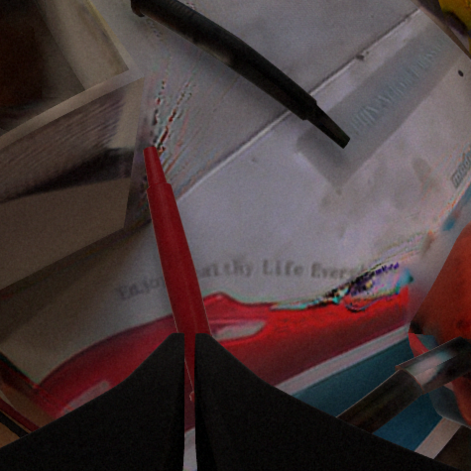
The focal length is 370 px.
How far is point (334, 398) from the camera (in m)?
0.12
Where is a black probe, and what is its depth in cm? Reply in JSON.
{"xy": [161, 1], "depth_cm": 14.2}
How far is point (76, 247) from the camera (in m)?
0.13
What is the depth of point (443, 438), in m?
0.11
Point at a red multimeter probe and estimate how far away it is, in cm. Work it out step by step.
Position in the image: (174, 246)
Edge pixels: (163, 276), (195, 269)
Size in pixels = sqrt((195 - 163)**2 + (276 - 269)**2) = 33 px
Actual size ~ 1.1 cm
Depth = focal length * actual size / size in pixels = 370 * 1.1 / 33 = 12.3 cm
